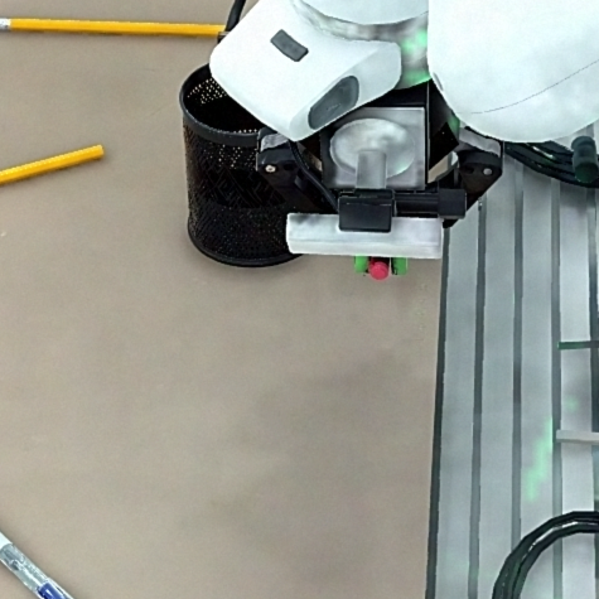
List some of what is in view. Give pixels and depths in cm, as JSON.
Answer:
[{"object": "yellow writing utensil", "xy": [93, 25], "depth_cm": 188.4}]

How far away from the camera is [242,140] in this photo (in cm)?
163.1

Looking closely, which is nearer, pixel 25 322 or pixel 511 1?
pixel 511 1

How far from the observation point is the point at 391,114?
55.61 inches

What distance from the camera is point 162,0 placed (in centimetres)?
191.7

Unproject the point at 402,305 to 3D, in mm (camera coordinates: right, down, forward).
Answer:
(61, 4, 1659)

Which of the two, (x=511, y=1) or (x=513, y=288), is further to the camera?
(x=513, y=288)

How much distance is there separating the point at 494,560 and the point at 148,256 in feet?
0.908

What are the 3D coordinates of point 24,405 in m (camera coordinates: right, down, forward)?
(-0.156, 0.060, 1.600)

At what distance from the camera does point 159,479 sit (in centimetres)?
154.9

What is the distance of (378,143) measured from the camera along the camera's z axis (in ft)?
4.650

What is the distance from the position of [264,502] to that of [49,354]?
17.9 centimetres

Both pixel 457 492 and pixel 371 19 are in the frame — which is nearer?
pixel 371 19

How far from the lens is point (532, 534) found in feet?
5.535

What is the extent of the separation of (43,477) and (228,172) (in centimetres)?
22.0

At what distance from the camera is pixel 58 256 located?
5.590 ft

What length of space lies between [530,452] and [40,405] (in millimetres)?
338

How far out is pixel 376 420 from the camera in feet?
5.188
